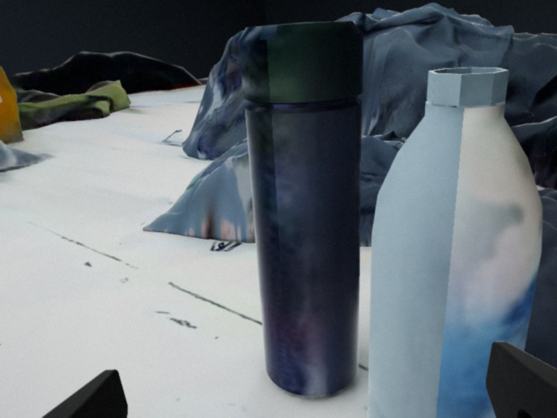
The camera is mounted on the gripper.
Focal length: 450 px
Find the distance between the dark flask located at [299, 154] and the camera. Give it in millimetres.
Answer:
231
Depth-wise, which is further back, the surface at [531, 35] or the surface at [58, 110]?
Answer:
surface at [58, 110]
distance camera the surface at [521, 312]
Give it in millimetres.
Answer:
180
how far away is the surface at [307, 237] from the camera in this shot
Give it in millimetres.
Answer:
248
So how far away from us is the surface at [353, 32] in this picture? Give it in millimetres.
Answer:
221
